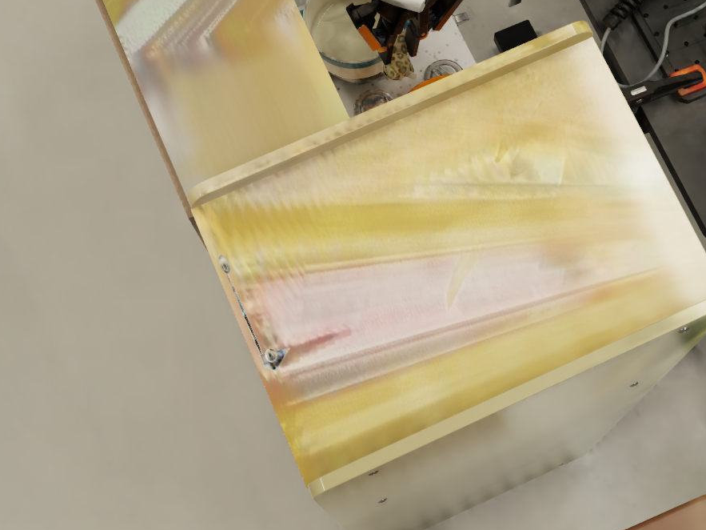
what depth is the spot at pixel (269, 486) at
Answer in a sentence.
Its depth is about 6.6 ft.
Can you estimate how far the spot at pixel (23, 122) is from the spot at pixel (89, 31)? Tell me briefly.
About 0.7 ft, straight-line.
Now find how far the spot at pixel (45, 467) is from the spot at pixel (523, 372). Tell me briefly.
Somewhere around 4.0 ft.
